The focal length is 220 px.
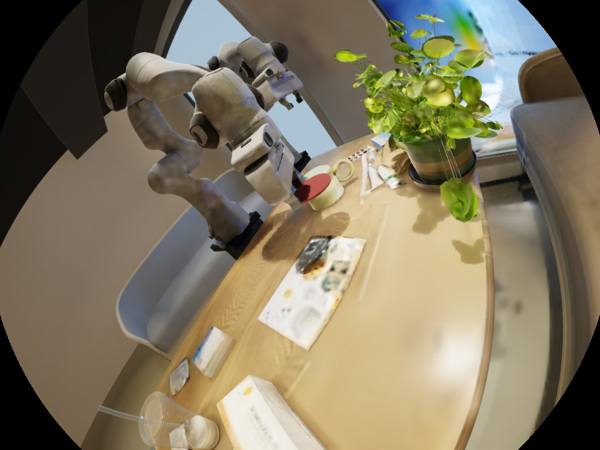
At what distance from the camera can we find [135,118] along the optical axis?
0.487 metres

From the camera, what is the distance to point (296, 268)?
1.433 ft

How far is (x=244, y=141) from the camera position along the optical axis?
0.325 meters

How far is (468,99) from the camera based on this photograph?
24.8cm

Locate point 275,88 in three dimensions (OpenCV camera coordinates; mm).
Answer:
(-75, -409, 557)

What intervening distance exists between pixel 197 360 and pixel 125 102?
27.31 inches

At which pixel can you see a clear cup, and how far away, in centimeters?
(207, 435), 19.5 centimeters

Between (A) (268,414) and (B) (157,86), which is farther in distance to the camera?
(B) (157,86)

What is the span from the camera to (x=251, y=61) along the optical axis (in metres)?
0.530

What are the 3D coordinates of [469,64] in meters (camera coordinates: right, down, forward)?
(0.201, -0.190, 0.147)

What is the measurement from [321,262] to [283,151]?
235 millimetres

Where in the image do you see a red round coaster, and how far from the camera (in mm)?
(303,190), 432 mm

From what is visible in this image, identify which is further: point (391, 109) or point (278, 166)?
point (278, 166)

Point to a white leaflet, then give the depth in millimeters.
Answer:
(309, 297), 354 millimeters

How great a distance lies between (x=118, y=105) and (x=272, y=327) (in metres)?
0.697

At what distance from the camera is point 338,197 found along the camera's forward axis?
0.537m

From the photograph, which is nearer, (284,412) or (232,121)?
(284,412)

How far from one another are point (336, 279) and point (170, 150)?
26.57 inches

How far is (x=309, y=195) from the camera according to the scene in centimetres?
39.8

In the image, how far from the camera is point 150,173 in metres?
0.551

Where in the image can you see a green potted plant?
[437, 141]
